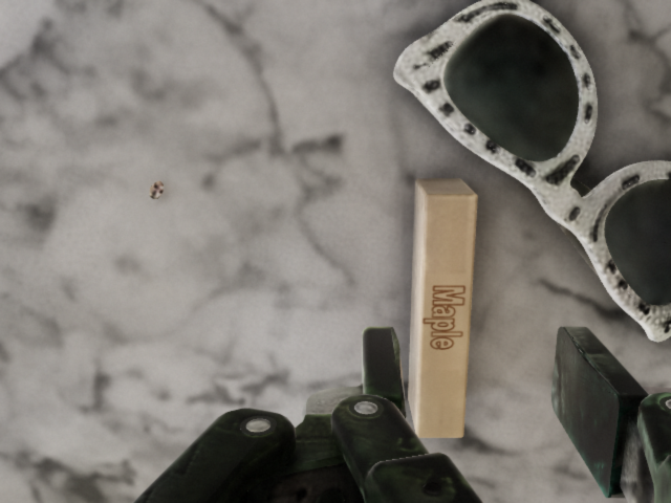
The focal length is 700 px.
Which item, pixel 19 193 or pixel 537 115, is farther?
pixel 19 193

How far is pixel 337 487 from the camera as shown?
116mm

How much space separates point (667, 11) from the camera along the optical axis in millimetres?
201

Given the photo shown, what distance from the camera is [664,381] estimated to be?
0.769ft

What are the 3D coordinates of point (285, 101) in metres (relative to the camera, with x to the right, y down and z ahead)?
(-0.015, -0.045, 0.208)

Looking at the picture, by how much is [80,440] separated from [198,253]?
3.15 inches

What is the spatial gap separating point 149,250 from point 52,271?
3.2cm

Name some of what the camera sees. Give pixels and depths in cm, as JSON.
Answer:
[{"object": "sunglasses", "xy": [520, 131], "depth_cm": 19.0}, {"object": "wooden block", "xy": [454, 222], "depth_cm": 19.2}]

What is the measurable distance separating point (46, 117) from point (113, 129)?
0.020 m

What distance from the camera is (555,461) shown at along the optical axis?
0.243 m

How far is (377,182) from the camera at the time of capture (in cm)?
21.5

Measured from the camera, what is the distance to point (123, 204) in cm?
21.6

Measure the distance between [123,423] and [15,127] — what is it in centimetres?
10.3

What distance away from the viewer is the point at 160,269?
0.728 feet

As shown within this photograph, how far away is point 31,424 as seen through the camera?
0.237m

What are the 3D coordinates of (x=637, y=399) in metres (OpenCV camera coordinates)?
(0.056, 0.027, 0.129)

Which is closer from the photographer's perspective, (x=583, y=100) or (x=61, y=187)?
(x=583, y=100)

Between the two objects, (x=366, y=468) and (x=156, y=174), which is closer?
(x=366, y=468)
